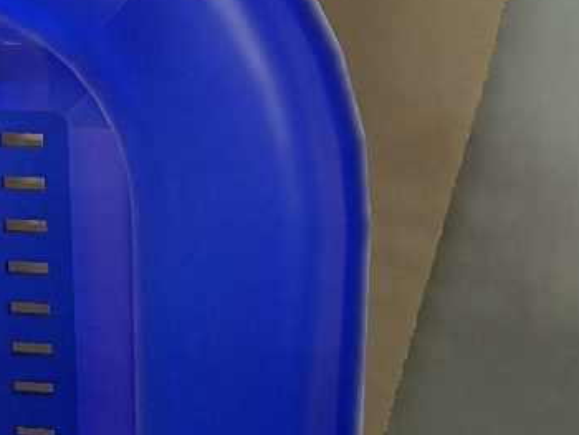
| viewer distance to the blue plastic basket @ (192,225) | 94 mm |
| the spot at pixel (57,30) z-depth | 92 mm |
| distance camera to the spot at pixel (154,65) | 91 mm |
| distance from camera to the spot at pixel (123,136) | 94 mm |
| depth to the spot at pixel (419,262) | 209 mm |
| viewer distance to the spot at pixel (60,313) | 210 mm |
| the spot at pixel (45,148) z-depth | 202 mm |
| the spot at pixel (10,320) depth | 211 mm |
